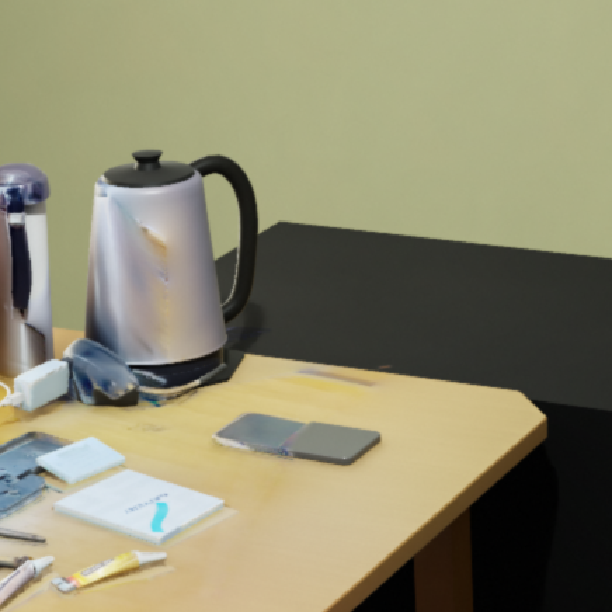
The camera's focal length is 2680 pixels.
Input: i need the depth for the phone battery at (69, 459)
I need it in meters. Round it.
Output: 2.6m.
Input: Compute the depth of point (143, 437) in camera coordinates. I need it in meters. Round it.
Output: 2.7m.
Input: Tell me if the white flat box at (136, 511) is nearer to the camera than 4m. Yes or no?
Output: Yes.
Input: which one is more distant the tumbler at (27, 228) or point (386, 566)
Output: The tumbler at (27, 228).
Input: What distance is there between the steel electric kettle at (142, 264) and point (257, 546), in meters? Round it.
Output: 0.4m.
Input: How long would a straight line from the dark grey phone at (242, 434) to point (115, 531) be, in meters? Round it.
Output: 0.2m.
